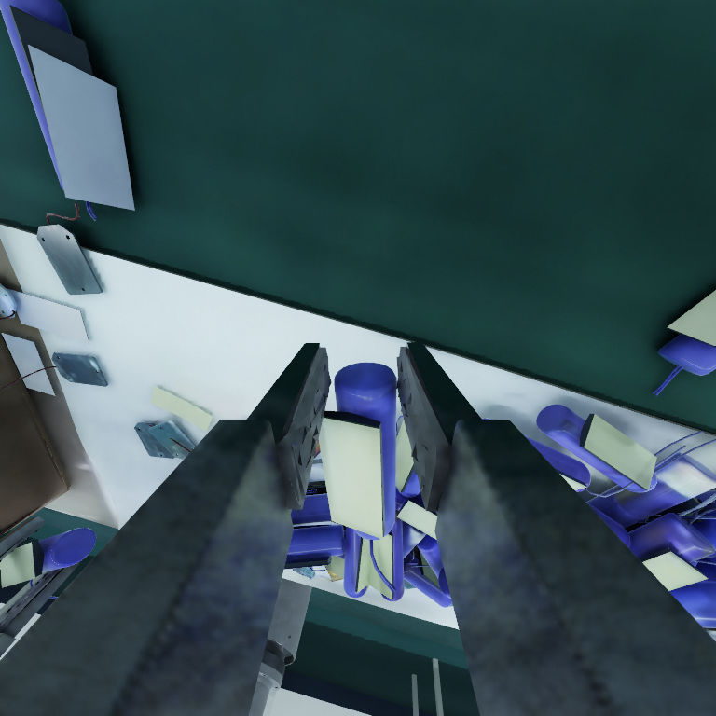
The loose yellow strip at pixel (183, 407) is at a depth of eighteen centimetres.
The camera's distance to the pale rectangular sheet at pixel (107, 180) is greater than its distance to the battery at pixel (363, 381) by five centimetres.
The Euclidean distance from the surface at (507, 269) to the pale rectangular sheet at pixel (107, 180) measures twenty centimetres.
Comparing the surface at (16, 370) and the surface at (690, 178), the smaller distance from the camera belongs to the surface at (690, 178).
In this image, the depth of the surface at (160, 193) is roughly thirteen centimetres.
